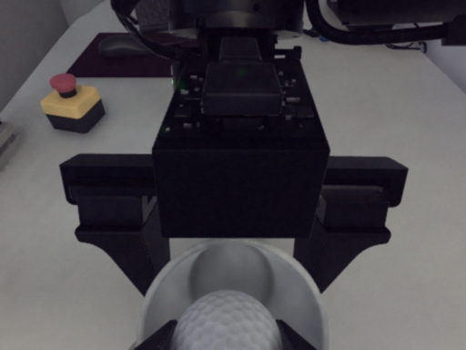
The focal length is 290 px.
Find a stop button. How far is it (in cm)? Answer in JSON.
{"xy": [69, 101], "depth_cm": 49.4}
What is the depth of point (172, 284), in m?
0.157
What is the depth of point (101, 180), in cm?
13.7
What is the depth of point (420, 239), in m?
0.384
